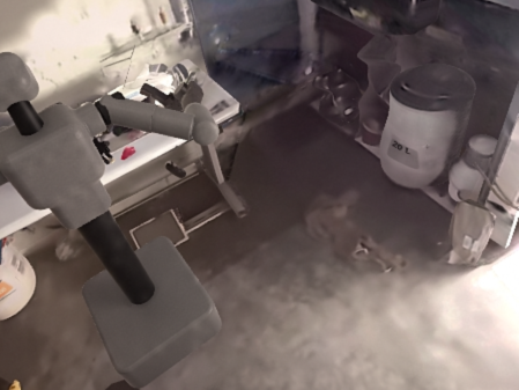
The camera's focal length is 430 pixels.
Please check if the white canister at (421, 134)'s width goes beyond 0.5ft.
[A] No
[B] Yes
B
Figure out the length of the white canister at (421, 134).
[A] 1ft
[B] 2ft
B
